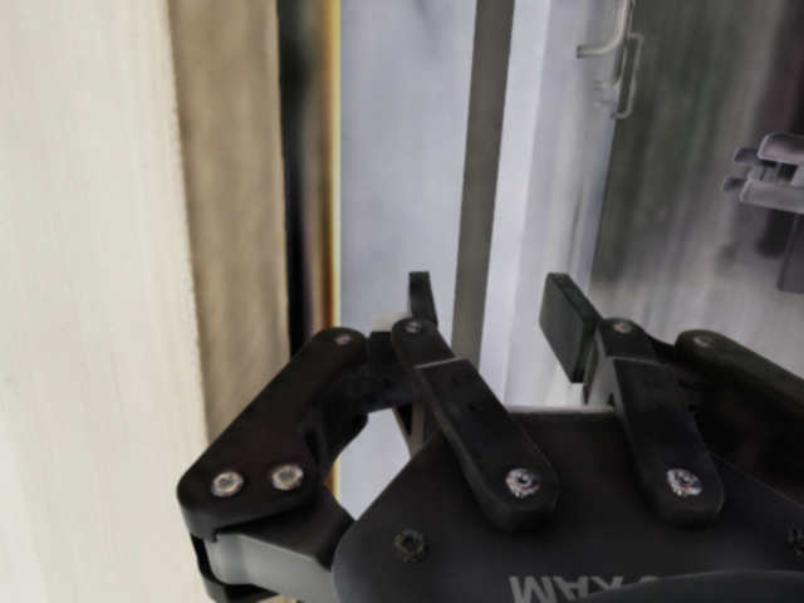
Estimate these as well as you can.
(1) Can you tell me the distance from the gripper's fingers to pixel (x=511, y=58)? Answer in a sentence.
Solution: The Euclidean distance from the gripper fingertips to pixel (x=511, y=58) is 149 mm.
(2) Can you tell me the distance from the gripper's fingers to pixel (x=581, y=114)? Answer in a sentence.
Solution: The Euclidean distance from the gripper fingertips to pixel (x=581, y=114) is 233 mm.
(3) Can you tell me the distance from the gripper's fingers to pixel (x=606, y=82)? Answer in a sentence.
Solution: The Euclidean distance from the gripper fingertips to pixel (x=606, y=82) is 342 mm.
